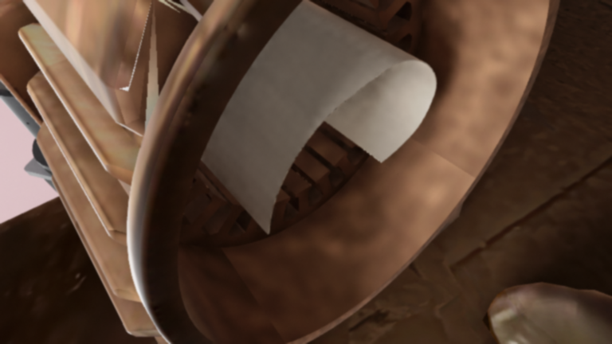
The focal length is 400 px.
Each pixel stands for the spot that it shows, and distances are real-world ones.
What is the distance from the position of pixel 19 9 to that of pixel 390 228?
0.443ft

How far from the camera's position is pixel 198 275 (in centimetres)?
11.6

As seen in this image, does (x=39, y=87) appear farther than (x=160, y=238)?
Yes

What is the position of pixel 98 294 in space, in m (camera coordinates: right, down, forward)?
(-0.117, 0.069, 0.227)

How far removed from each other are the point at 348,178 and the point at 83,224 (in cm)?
10.7

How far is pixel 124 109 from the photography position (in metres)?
0.061

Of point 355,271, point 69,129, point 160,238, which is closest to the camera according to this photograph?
point 160,238

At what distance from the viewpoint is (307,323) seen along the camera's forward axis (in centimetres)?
13.1

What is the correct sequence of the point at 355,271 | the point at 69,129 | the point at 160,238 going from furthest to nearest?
1. the point at 355,271
2. the point at 69,129
3. the point at 160,238

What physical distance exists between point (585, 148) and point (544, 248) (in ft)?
0.279

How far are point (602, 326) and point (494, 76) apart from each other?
0.100m

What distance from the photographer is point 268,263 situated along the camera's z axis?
0.146 meters

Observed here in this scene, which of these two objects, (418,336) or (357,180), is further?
(418,336)

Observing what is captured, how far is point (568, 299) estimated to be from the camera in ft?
0.521

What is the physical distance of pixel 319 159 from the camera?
0.178 meters

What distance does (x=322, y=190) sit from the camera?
16.3 cm

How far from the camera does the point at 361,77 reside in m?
0.104

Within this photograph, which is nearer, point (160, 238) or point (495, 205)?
point (160, 238)

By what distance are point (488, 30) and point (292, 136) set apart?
0.240 feet

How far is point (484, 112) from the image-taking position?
0.464ft

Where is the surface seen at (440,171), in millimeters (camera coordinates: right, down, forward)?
(52, 0, 156)

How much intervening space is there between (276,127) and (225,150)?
0.022m

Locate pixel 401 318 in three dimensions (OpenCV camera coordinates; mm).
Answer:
(47, 73, 200)
